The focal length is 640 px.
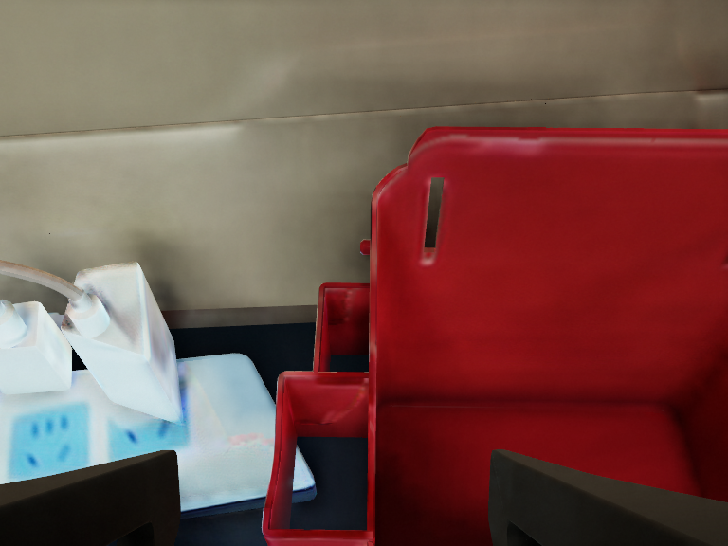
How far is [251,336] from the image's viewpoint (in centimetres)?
33.9

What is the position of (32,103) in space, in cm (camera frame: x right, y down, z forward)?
(-12.3, -6.3, 23.8)

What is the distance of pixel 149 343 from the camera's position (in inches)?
9.65

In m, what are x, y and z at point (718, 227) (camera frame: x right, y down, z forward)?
(0.120, -0.015, 0.217)

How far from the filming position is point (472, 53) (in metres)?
0.232

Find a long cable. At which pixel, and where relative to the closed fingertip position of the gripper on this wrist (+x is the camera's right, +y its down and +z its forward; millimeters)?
[48, 280], offset (-98, -36, 93)

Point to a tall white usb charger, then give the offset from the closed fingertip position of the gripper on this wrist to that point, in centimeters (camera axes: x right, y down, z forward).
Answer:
(134, 336), offset (-8.0, -1.5, 12.2)

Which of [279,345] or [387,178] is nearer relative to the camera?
[387,178]

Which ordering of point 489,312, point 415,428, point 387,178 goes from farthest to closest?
1. point 415,428
2. point 489,312
3. point 387,178

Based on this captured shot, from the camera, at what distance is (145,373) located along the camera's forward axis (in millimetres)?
248

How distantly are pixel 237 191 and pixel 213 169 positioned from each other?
1.6cm

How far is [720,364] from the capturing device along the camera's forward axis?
0.270 metres

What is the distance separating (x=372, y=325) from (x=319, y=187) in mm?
114

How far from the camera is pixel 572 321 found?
0.260 meters

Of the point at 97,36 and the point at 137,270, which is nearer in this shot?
the point at 97,36

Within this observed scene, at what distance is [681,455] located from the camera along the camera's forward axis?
0.298 m

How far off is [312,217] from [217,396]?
0.093 metres

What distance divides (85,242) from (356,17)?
17.0 cm

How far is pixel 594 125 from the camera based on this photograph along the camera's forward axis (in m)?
0.262
